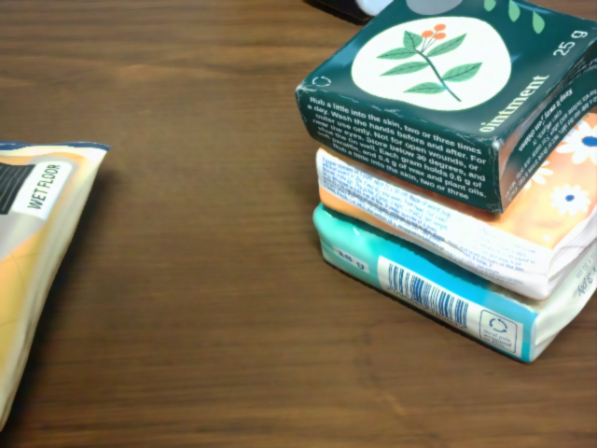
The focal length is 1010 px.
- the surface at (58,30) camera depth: 0.418 m
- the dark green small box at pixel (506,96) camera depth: 0.247 m
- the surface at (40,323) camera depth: 0.294 m
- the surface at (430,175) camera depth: 0.245 m
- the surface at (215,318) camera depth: 0.293 m
